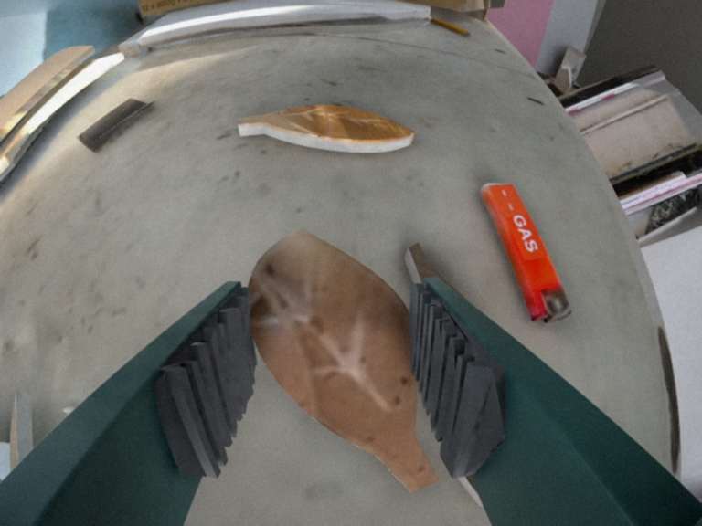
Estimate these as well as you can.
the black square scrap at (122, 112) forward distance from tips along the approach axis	7.1 inches.
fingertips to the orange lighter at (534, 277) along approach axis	1.9 inches.
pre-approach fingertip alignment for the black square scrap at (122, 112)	Left 8.0 inches / up 4.8 inches.
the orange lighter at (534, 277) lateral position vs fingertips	Right 3.7 inches.
